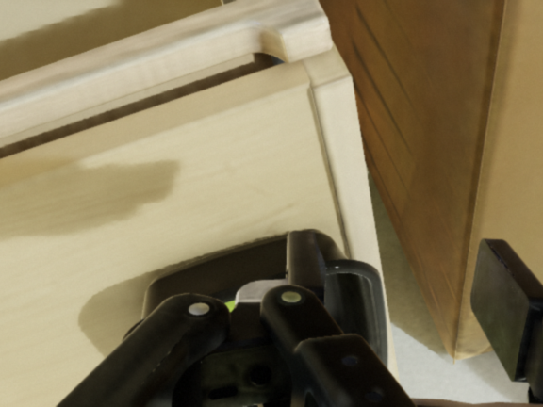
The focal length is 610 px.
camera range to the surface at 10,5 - 402 millimeters
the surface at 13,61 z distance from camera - 433 millimeters
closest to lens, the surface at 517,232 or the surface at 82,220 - the surface at 82,220
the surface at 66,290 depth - 347 millimeters
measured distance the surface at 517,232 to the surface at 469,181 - 84 millimeters
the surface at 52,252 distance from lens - 320 millimeters
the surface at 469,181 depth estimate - 454 millimeters
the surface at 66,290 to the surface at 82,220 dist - 60 millimeters
